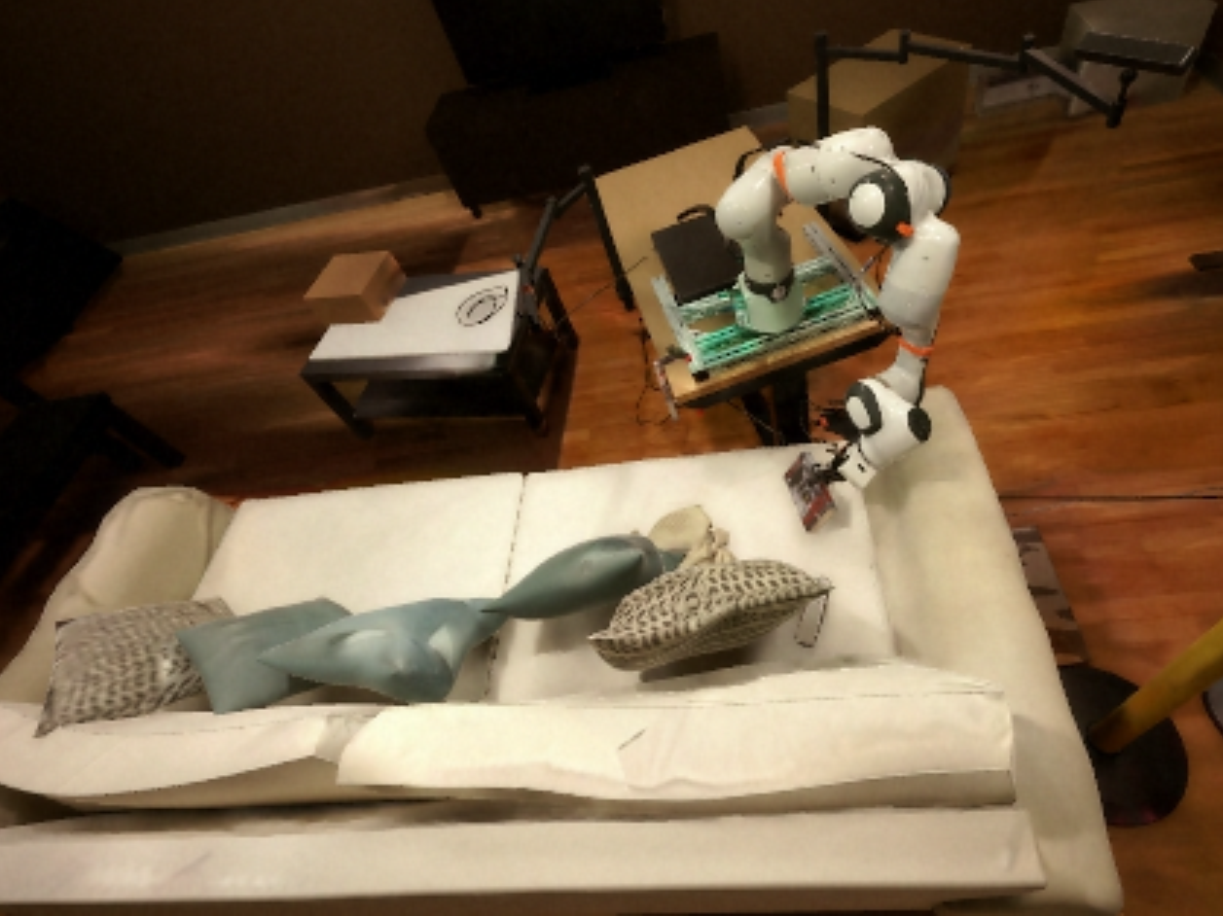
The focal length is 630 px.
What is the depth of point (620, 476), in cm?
175.0
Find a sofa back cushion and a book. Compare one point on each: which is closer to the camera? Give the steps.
Sofa back cushion: at (923, 722), depth: about 88.8 cm
Book: at (812, 517), depth: about 149.9 cm
Comparison: 88.8 < 149.9
Answer: sofa back cushion
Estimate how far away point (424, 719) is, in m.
1.068
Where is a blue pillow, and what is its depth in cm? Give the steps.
Location: (588, 573)
Edges: (478, 612), (662, 550)
Size in pixels = sqrt((662 - 478)^2 + (612 - 550)^2) = 194 px
True size: about 40.3 cm
Depth = focal length * true size / size in pixels = 630 * 40.3 / 194 = 130.9 cm
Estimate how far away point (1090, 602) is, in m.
1.780
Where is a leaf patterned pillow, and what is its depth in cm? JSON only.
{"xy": [100, 657], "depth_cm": 139.1}
